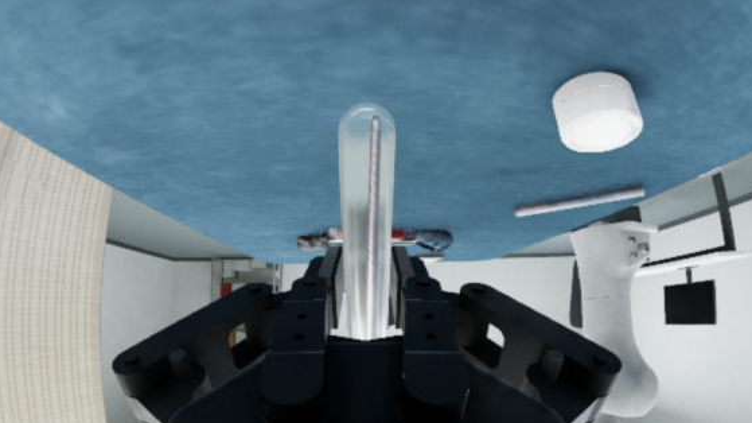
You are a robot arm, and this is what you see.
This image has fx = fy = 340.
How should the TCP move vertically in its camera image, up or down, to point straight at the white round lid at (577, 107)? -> Up
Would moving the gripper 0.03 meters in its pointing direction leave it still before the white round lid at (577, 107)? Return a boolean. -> True
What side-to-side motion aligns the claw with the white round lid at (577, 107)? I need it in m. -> Right 0.126 meters
